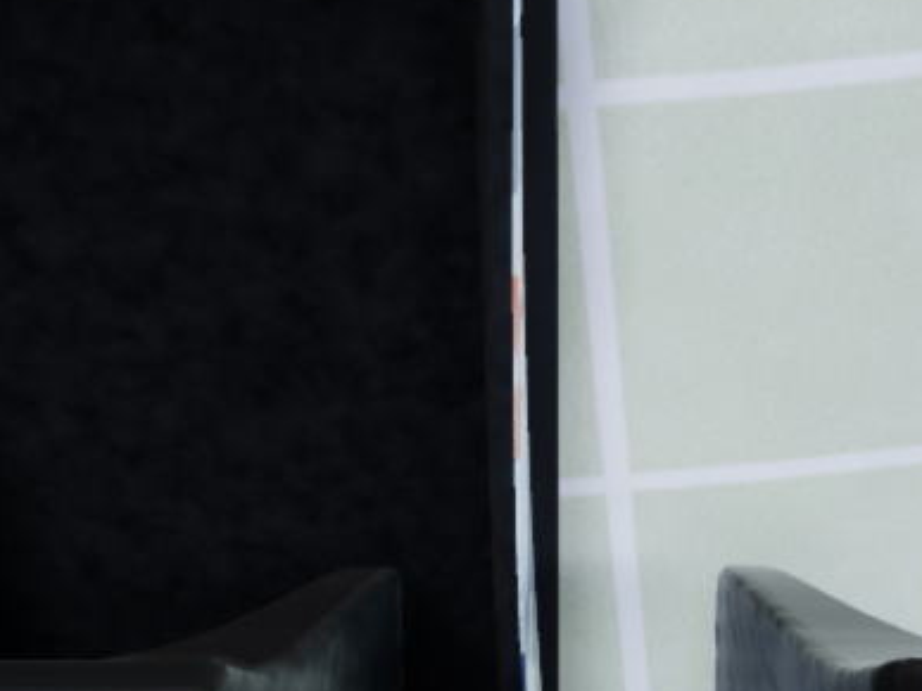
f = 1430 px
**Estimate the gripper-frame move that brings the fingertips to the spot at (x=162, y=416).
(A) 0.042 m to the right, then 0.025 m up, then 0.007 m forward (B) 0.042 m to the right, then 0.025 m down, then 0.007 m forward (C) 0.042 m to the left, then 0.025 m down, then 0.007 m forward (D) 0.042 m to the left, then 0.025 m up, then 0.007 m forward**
(D) 0.042 m to the left, then 0.025 m up, then 0.007 m forward

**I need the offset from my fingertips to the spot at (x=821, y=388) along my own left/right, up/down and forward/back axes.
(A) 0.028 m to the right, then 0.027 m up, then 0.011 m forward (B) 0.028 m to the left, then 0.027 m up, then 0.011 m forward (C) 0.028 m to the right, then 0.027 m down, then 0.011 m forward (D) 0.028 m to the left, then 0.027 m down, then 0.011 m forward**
(A) 0.028 m to the right, then 0.027 m up, then 0.011 m forward

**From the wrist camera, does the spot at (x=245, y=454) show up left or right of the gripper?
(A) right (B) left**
(B) left

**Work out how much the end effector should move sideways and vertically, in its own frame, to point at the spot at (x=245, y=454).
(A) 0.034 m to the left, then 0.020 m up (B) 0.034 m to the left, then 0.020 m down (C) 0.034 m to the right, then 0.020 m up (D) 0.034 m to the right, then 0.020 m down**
(A) 0.034 m to the left, then 0.020 m up

